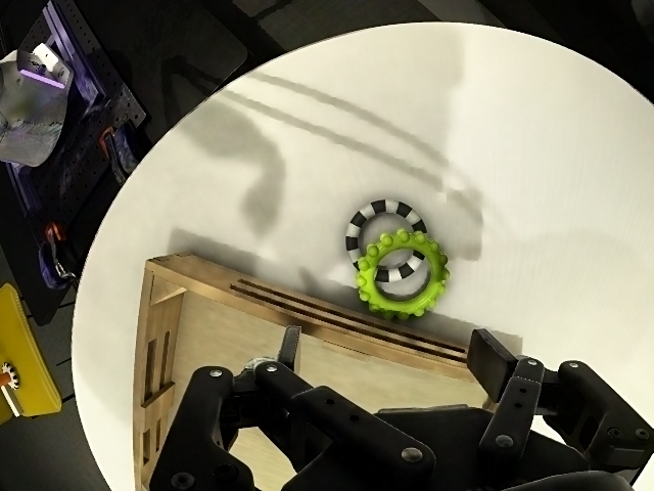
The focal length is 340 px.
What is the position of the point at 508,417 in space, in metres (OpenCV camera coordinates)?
(0.049, 0.047, 0.074)

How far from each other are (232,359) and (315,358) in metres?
0.073

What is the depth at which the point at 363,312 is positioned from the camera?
9.95 inches

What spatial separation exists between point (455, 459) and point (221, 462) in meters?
0.057

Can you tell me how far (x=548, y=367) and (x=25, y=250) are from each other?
0.778 meters

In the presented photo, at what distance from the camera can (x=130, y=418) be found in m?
0.301

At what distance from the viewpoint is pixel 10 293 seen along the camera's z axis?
2.358 ft

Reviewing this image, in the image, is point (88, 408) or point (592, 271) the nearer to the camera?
point (592, 271)

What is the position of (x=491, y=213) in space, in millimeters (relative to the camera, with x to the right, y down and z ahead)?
(124, -24, 233)

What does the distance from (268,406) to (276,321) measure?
0.335 ft

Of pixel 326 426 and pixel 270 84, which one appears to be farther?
pixel 270 84

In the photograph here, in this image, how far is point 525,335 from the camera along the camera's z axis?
0.236m

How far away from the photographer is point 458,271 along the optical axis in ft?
0.788

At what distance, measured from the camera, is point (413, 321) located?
248mm

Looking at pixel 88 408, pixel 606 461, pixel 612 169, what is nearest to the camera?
pixel 606 461

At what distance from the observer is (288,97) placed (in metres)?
0.246

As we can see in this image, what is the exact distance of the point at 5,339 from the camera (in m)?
0.750
